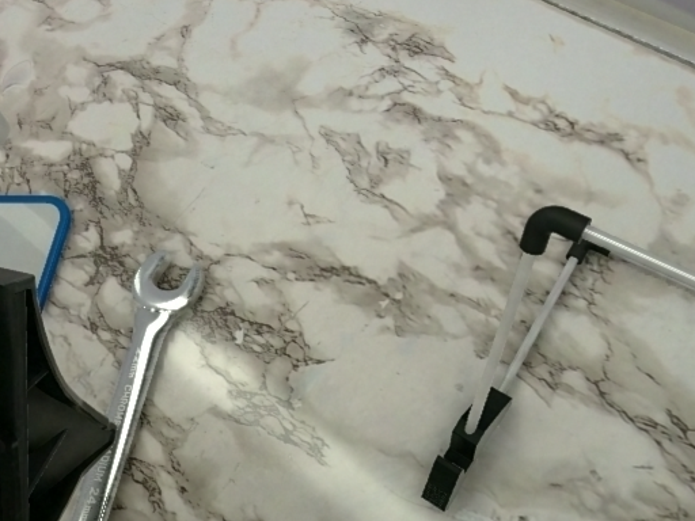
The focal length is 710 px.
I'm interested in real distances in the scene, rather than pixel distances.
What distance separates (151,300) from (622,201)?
0.924 ft

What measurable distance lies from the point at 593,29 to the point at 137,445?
1.269 ft

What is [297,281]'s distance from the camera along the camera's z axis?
42.3 cm

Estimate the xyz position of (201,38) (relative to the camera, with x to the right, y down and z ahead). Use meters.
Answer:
(-0.108, -0.163, 0.536)

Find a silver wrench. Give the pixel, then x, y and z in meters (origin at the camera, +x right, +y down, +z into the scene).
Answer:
(152, 303), at (-0.116, 0.026, 0.423)

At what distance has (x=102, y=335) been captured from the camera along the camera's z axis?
0.43 meters

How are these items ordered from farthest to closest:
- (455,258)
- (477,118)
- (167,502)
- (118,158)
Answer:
(118,158) → (477,118) → (455,258) → (167,502)

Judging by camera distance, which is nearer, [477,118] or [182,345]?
[182,345]

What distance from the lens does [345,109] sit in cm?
48.0

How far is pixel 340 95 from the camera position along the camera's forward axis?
48.7 cm

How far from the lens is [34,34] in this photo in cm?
57.1

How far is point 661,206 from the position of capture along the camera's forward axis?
40.5cm

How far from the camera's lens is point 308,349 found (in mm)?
401

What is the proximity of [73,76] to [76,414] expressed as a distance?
33.9cm

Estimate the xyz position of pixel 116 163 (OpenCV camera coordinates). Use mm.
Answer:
(-158, -66, 493)

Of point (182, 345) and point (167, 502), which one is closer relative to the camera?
point (167, 502)

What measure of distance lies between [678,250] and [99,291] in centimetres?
34.2

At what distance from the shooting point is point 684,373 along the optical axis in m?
0.36
